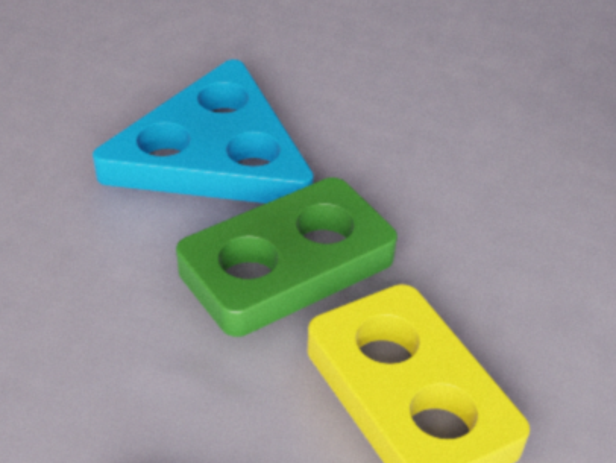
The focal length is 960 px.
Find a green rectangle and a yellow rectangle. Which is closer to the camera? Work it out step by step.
Green rectangle: at (301, 263), depth ~ 20.5 cm
Yellow rectangle: at (381, 406), depth ~ 18.1 cm
Depths: 18.1 < 20.5
Closer to the camera: yellow rectangle
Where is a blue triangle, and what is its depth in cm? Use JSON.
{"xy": [187, 113], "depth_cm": 23.7}
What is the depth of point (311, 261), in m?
0.205
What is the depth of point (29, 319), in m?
0.204
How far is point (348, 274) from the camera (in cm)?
20.8
